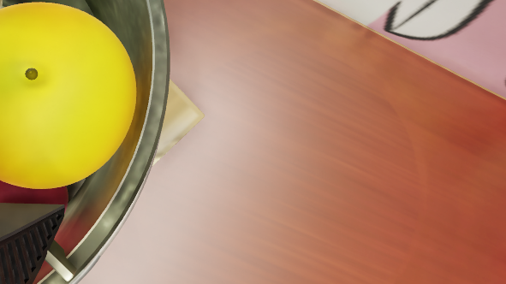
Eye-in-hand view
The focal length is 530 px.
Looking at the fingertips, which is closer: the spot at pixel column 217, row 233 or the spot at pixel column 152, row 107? spot at pixel column 152, row 107
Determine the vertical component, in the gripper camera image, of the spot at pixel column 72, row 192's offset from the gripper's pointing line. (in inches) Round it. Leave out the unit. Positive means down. +2
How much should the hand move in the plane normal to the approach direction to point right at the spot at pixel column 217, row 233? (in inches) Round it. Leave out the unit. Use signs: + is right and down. +2, +4
